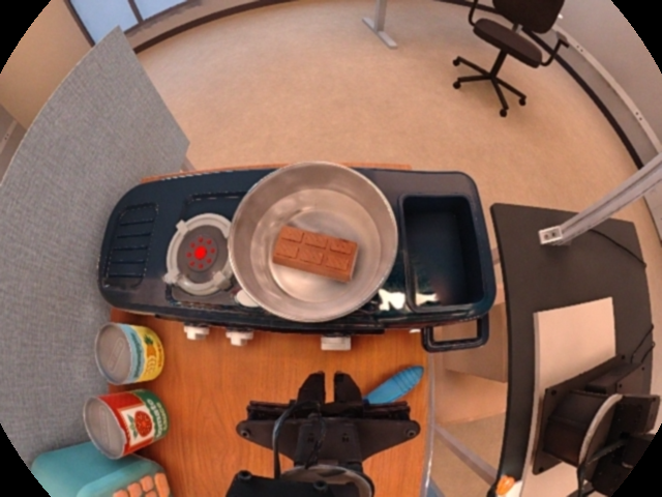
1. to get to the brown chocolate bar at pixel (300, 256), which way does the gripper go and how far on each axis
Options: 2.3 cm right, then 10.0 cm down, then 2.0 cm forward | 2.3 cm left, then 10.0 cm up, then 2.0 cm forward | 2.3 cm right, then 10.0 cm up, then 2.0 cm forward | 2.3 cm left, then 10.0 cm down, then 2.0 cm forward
2.3 cm left, then 10.0 cm up, then 2.0 cm forward
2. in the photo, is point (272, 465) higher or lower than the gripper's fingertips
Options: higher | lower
lower
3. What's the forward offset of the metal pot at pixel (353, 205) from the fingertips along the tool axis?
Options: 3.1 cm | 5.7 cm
3.1 cm
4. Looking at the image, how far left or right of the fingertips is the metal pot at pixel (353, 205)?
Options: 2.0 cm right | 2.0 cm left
2.0 cm right
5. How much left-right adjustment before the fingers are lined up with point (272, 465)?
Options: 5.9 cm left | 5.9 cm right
5.9 cm left
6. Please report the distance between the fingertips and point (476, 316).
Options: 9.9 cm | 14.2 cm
14.2 cm
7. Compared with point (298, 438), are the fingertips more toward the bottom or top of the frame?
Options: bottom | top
top
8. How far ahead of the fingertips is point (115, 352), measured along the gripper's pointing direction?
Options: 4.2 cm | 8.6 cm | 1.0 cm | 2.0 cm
1.0 cm
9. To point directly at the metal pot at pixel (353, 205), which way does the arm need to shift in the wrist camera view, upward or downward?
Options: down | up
up
